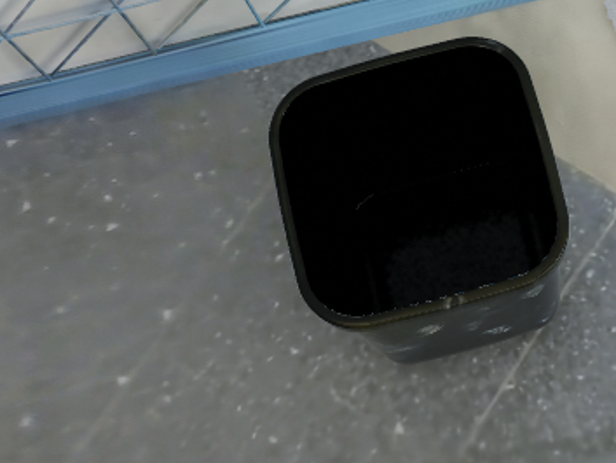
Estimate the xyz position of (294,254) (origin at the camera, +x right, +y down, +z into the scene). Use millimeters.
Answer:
(-11, 18, 1204)

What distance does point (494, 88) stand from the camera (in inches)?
50.58

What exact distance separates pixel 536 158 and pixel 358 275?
0.238 meters

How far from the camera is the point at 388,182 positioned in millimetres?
1442

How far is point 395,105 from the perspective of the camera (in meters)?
1.301

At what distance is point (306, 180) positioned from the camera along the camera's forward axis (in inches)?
50.97

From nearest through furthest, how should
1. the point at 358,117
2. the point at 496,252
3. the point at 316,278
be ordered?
the point at 316,278 < the point at 358,117 < the point at 496,252

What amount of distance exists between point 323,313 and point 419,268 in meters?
0.253

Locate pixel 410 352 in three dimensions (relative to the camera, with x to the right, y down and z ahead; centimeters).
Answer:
(9.0, 10.6, 133.6)

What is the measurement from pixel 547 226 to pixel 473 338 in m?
0.119

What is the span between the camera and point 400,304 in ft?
4.631

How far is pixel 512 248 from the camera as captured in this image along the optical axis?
4.601ft

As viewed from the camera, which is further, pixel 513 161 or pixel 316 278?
pixel 513 161

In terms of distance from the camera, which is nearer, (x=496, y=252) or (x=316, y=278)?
(x=316, y=278)

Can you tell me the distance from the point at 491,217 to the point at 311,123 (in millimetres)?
225

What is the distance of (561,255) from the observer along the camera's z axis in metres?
1.157

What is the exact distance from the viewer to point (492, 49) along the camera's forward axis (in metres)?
1.218

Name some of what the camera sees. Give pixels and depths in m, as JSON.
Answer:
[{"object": "black bin", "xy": [463, 144], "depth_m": 1.393}]
